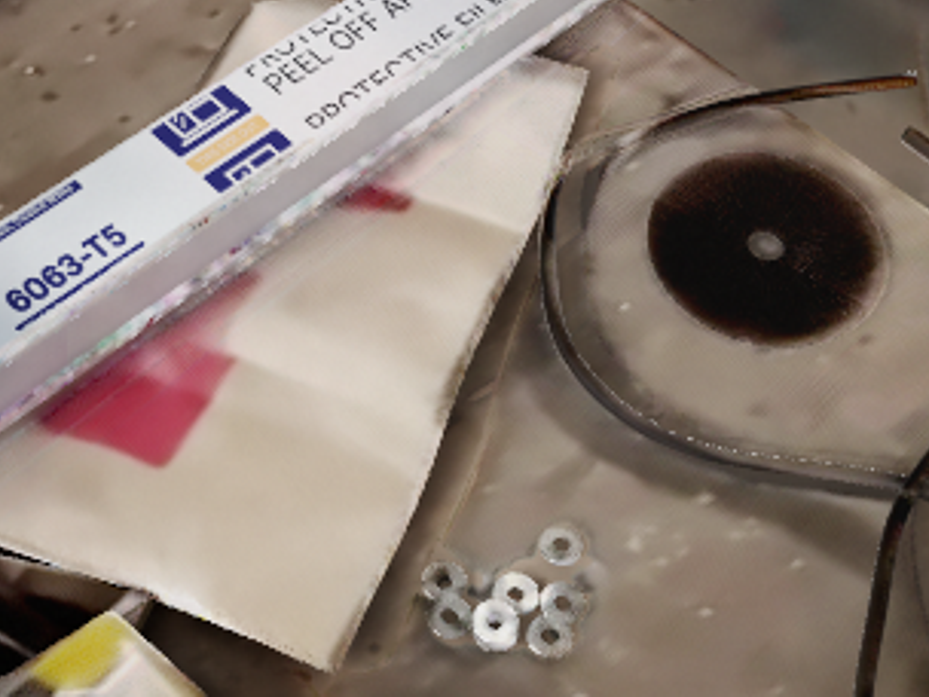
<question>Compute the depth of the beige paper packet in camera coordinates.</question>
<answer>732 mm</answer>
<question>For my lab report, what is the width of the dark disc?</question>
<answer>103 mm</answer>
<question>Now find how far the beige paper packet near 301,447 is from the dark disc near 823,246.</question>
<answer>254 mm</answer>
